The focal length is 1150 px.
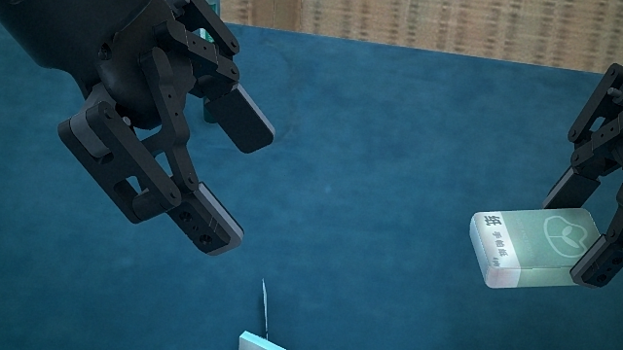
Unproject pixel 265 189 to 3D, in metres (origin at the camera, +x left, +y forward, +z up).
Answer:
(0.037, 0.926, -0.011)

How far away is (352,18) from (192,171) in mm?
973

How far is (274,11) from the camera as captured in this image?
4.905 feet

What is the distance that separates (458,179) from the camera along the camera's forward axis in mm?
944

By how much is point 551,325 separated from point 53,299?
0.357 m

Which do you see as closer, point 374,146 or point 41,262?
point 41,262

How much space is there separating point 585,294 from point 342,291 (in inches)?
7.07

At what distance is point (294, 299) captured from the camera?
83.3 cm

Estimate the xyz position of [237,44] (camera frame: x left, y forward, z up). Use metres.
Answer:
(0.040, 0.617, 0.070)

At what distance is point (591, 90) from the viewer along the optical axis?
1.047m

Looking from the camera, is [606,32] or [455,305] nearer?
[455,305]

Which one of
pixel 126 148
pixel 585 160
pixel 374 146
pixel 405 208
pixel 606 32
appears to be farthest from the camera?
pixel 606 32

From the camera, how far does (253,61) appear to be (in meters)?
1.064

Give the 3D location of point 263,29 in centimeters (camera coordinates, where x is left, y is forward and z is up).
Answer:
(4.6, 110.6, 14.0)

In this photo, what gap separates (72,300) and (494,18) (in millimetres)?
792

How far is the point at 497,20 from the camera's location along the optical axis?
1445mm

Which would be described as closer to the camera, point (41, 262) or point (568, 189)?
point (568, 189)

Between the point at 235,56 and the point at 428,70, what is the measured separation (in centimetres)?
18.0

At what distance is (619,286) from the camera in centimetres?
85.6

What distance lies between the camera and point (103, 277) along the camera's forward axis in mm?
844

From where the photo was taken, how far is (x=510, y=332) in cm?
81.6

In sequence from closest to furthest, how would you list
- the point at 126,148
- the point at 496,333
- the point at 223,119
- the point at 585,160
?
the point at 126,148 → the point at 223,119 → the point at 585,160 → the point at 496,333

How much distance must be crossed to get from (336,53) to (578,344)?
0.392 metres
